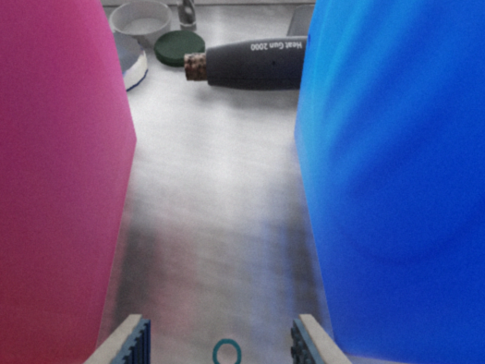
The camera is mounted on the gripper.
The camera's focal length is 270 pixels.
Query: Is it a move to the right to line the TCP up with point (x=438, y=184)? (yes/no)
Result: Yes.
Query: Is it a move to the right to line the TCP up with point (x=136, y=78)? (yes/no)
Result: No.
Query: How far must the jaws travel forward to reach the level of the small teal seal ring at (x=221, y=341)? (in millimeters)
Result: Looks like 132 millimeters.
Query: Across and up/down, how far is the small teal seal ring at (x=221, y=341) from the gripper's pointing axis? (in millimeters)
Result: It's 3 millimeters left and 73 millimeters down.
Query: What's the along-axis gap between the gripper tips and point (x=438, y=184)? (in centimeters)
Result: Point (x=438, y=184): 2.7 centimeters.
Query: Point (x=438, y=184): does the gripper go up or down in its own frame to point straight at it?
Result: Shift up.
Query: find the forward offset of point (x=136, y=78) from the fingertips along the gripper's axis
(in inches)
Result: 12.3 inches forward.
